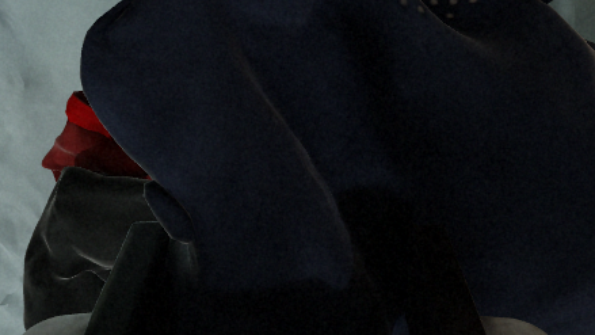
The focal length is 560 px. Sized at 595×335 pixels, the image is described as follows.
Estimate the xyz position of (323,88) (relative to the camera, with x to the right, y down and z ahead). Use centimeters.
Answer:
(0.6, -1.8, 12.8)

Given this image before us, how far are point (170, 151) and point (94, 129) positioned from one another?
0.283m

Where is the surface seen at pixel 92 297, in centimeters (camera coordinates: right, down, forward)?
(-12.8, 8.1, 34.9)

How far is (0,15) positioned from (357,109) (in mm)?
344

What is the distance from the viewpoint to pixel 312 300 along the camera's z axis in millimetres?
92

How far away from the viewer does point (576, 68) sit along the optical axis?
0.395 ft

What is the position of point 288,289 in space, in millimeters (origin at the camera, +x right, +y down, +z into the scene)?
(-2, 20, 90)

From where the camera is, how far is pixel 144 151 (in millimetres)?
85

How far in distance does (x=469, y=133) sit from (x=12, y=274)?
1.564 ft

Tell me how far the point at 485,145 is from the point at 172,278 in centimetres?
6.6

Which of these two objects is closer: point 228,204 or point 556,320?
point 228,204

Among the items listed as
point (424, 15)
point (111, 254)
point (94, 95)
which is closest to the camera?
point (94, 95)

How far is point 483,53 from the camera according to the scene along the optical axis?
11.4 centimetres

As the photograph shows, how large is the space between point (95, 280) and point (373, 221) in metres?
0.268

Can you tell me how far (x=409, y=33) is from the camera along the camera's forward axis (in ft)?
0.365

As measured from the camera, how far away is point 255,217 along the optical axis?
88 mm

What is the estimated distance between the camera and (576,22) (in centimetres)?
31.1

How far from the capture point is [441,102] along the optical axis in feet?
0.369

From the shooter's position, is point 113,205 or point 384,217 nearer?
point 384,217

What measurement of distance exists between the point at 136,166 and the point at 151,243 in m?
0.255

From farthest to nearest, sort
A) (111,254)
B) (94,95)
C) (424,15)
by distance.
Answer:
(111,254) > (424,15) > (94,95)

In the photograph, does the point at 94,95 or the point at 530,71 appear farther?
the point at 530,71

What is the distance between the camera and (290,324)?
9.2 centimetres
